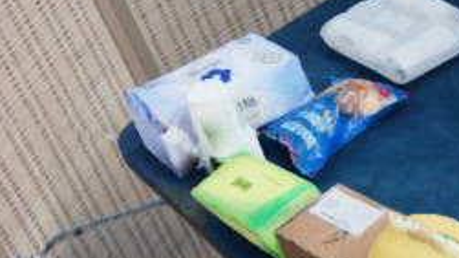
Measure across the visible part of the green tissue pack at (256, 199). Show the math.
True size ≈ 8.8 cm
Opposite edges: (236, 230), (279, 168)
Size in pixels = sqrt((279 - 236)^2 + (230 - 168)^2) = 75 px
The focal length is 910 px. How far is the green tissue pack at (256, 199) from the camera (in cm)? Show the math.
Depth = focal length * true size / size in pixels = 910 * 8.8 / 75 = 106.8 cm
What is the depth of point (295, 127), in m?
1.141
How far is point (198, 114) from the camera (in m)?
1.091
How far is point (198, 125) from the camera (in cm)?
110.2
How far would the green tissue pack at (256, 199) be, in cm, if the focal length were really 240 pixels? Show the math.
Depth = focal length * true size / size in pixels = 240 * 8.8 / 75 = 28.2 cm
